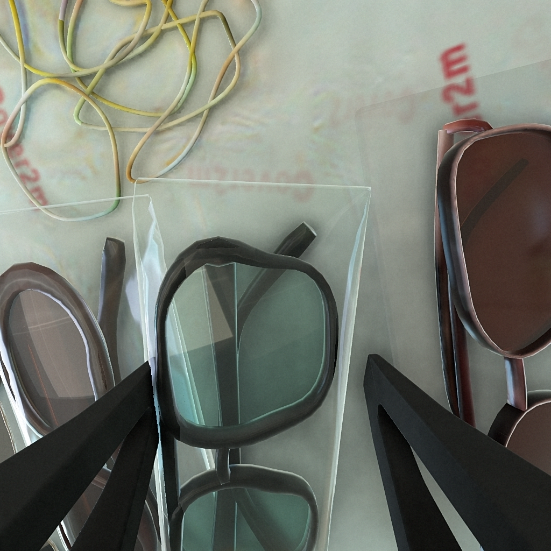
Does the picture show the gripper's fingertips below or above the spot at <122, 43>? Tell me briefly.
In the picture, the gripper's fingertips are below the spot at <122, 43>.
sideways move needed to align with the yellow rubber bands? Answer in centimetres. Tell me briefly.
4.3 cm left.
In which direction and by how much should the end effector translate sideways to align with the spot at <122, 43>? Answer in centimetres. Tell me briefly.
4.8 cm left, approximately.
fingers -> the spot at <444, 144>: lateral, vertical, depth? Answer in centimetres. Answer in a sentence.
5.2 cm right, 6.4 cm up and 2.4 cm forward to get there.
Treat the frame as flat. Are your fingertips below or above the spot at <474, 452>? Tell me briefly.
The fingertips appear above the spot at <474, 452> in the frame.
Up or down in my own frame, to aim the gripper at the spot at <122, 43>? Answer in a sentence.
In the end effector's frame, the vertical direction toward the spot at <122, 43> is up.
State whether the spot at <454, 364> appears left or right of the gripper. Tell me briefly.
Confirmed: right.
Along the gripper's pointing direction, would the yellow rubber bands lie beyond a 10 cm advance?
nope
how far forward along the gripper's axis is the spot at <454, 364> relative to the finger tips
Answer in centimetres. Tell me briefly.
The spot at <454, 364>: 0.7 cm.
